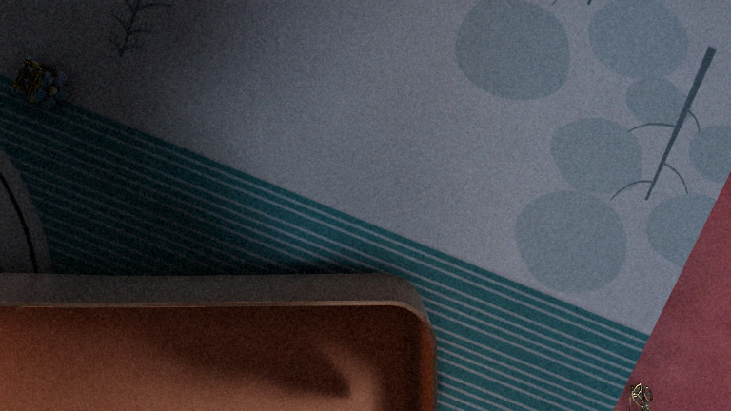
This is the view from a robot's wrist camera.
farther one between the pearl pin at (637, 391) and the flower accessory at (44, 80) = The pearl pin
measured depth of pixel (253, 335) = 25.2 centimeters
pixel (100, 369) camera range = 25.3 centimeters
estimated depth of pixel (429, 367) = 21.5 centimeters
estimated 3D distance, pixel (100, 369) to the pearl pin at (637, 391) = 30.7 centimeters
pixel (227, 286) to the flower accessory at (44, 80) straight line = 10.5 centimeters
